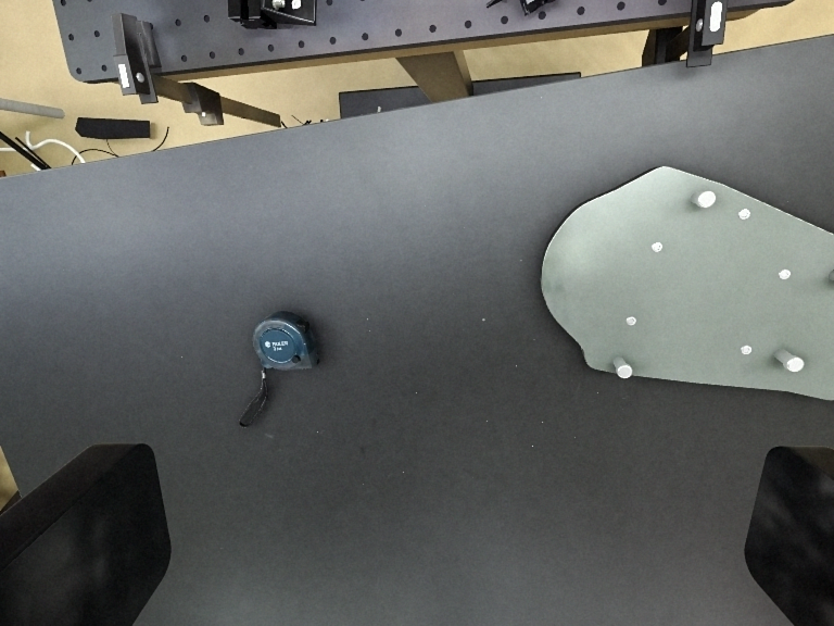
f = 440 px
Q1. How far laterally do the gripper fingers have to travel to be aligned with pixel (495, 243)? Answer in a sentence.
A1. Measured sideways from the fingers, the position of pixel (495, 243) is 7cm to the right.

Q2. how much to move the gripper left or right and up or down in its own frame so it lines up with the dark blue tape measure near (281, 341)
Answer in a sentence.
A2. The in-plane displacement from the gripper axis to the dark blue tape measure near (281, 341) amounts to 15cm to the left and 11cm down.

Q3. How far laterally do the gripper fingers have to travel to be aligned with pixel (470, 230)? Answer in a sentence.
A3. Measured sideways from the fingers, the position of pixel (470, 230) is 5cm to the right.

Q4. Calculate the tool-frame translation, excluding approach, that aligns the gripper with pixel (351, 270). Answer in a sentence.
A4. The sideways and vertical offset from the gripper's axis to pixel (351, 270) is 7cm to the left and 4cm down.

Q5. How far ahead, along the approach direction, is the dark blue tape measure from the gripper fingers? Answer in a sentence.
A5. In the gripper's forward direction, the gap from the tips to the dark blue tape measure measures 37cm.

